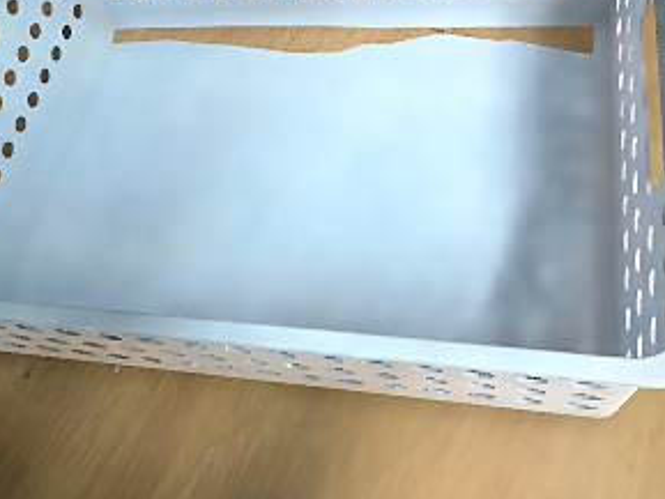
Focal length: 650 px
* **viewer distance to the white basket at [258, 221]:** 288 mm
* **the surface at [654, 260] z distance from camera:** 183 mm
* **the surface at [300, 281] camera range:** 270 mm
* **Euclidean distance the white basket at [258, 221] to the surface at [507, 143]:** 113 mm
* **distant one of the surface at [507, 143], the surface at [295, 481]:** the surface at [507, 143]
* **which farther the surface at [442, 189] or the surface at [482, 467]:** the surface at [442, 189]
